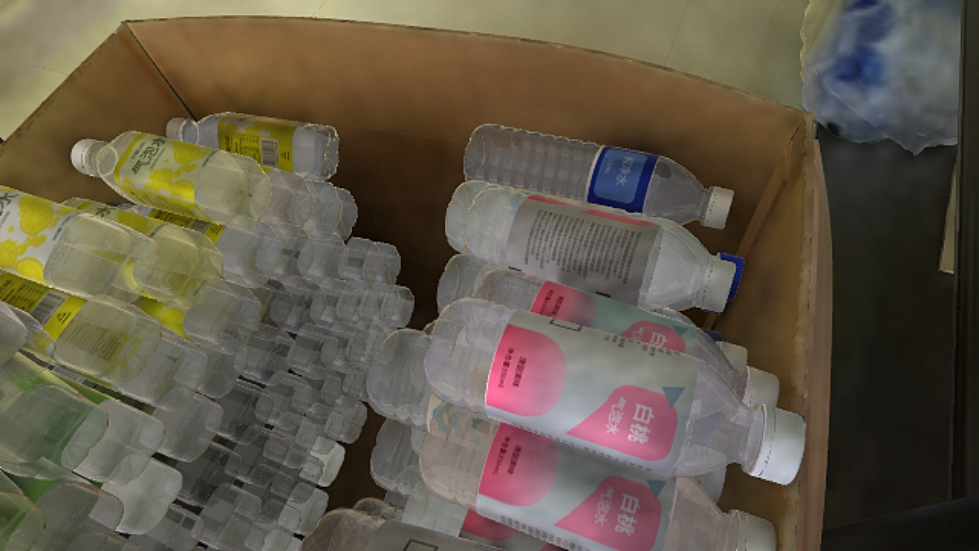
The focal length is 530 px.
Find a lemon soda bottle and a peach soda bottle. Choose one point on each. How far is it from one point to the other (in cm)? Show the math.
Lemon soda bottle: pixel (91, 270), depth ≈ 33.3 cm
Peach soda bottle: pixel (539, 381), depth ≈ 24.1 cm
Gap in the image plane ≈ 27.6 cm
Depth gap = 33.3 − 24.1 = 9.2 cm
Straight-line distance = √(gap in the image plane² + depth gap²) = √(27.6² + 9.2²) = 29.1 cm
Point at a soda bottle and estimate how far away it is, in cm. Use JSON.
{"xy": [35, 441], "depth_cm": 33.0}
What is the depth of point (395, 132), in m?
0.543
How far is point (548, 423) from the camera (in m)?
0.244
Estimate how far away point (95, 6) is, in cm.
136.2
